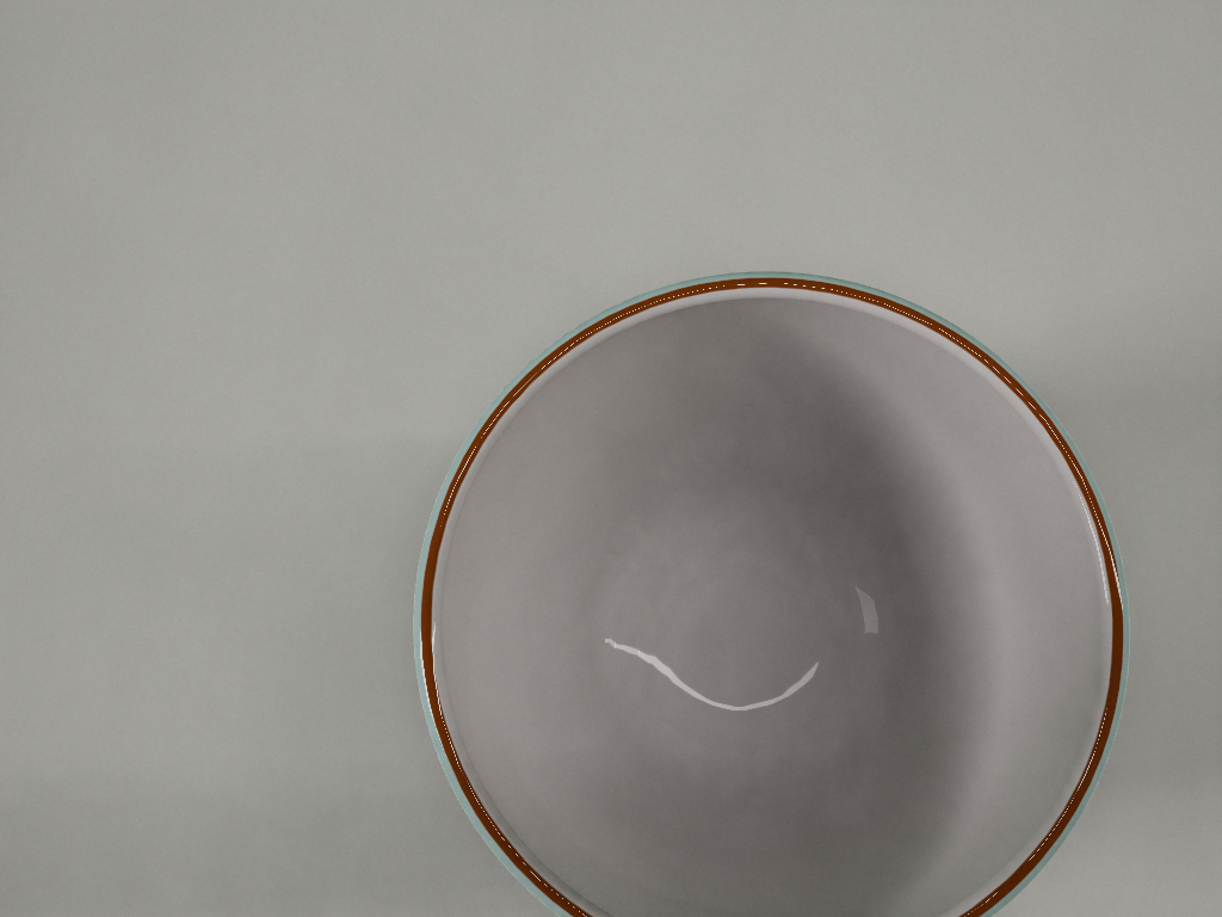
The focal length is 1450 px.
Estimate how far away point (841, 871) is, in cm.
17.9
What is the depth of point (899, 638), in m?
0.209
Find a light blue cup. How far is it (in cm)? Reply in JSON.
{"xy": [894, 645], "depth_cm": 20.9}
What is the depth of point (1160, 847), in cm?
21.5
